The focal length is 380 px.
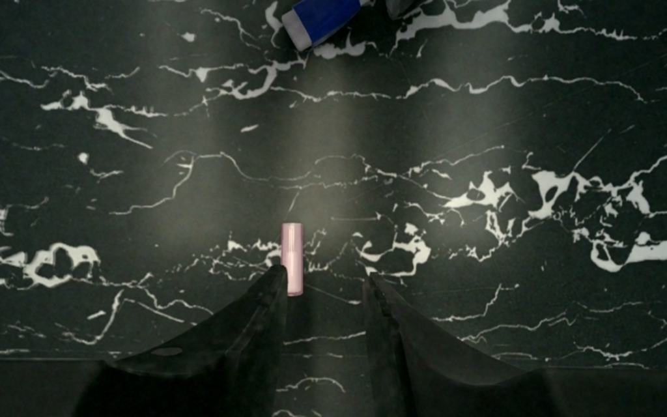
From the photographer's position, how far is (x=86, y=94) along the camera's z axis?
215mm

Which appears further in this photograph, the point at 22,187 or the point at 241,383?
the point at 22,187

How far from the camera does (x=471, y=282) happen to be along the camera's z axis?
22.3cm

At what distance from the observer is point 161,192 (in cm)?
21.9

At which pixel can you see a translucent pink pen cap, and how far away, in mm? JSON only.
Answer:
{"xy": [294, 242], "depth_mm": 209}

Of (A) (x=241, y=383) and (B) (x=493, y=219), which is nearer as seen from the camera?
(A) (x=241, y=383)

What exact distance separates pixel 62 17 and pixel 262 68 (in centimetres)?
11.4

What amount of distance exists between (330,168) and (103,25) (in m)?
0.15

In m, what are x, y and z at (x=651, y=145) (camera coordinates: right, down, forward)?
(0.180, -0.036, 0.218)

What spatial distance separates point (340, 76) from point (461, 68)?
0.07 metres

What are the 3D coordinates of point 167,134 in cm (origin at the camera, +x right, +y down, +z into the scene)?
(-9.4, -4.2, 21.7)

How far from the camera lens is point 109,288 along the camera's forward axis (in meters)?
0.22

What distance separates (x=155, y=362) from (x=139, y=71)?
19.8cm

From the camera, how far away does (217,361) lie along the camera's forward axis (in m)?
0.07

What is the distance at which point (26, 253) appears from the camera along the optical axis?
221mm

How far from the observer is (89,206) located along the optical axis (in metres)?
0.22

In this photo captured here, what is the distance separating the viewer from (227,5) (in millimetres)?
213
